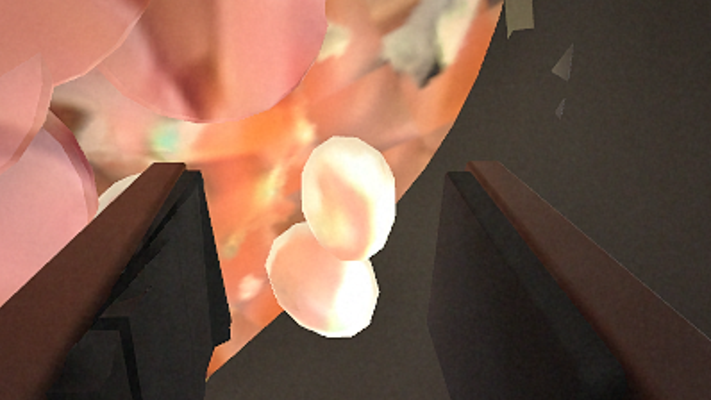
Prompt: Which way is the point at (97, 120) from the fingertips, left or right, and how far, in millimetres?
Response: It's 39 millimeters to the left.

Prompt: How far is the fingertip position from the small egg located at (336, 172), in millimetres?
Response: Looks like 28 millimeters.

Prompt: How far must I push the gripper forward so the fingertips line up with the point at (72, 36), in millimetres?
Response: The point at (72, 36): 9 millimeters.

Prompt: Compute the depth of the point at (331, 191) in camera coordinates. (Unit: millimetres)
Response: That's 91 millimeters.

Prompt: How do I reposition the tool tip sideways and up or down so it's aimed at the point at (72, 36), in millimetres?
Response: 33 millimeters to the left and 28 millimeters up, then it's aligned.

